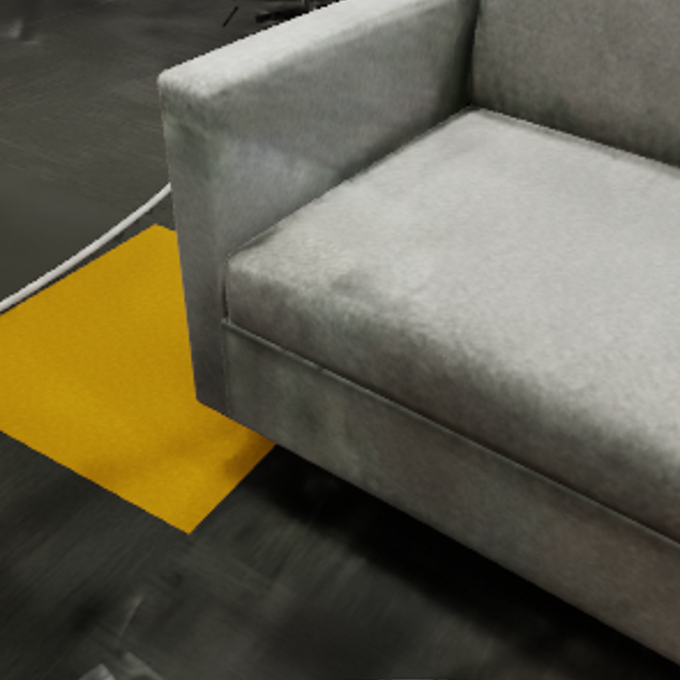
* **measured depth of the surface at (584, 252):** 0.92 m
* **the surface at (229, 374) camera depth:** 1.02 m
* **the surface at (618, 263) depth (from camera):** 0.90 m
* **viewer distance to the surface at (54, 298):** 1.55 m
